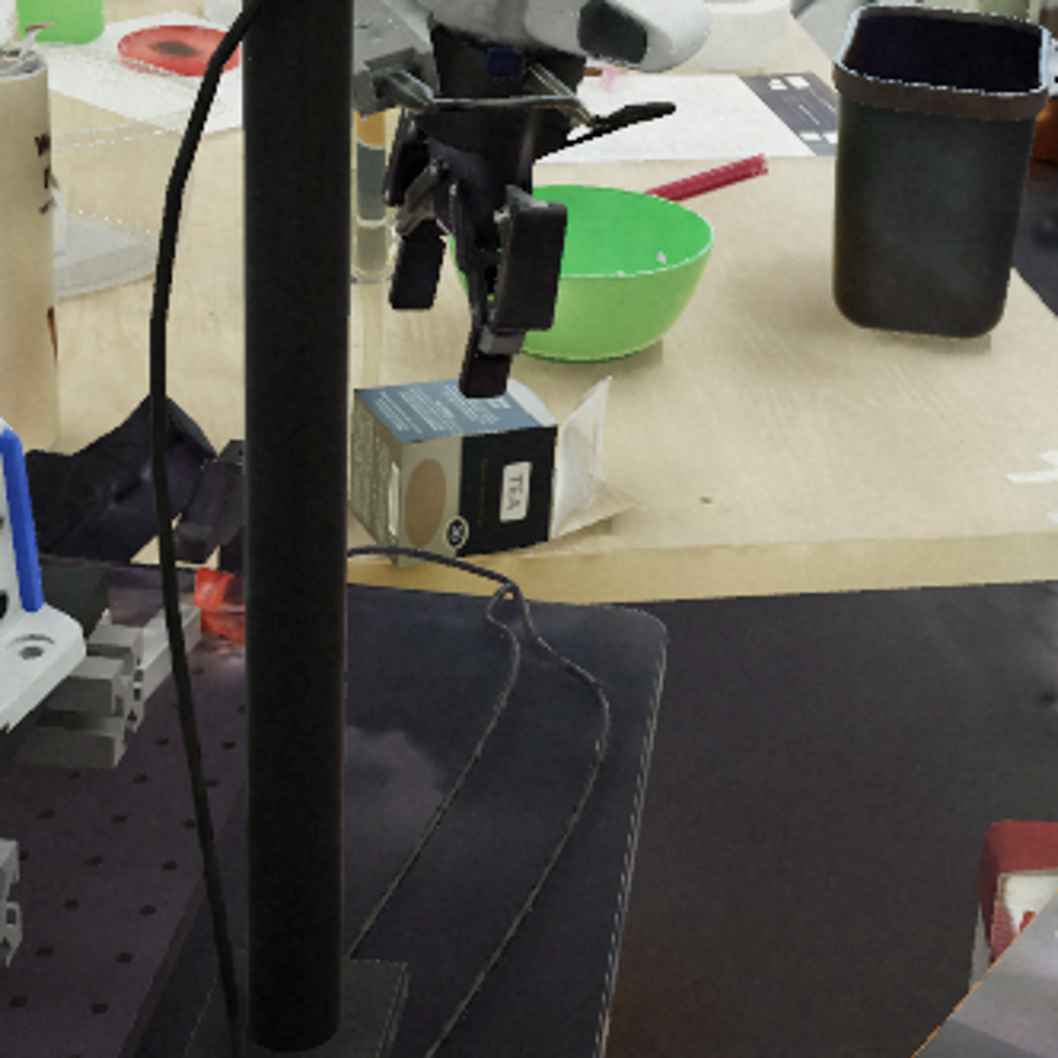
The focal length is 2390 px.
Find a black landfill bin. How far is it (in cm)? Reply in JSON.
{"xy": [906, 259], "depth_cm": 142.3}
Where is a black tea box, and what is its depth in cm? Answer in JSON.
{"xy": [409, 470], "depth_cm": 111.0}
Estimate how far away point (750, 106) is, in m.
1.881
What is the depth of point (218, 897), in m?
0.687
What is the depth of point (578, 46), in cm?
103.8
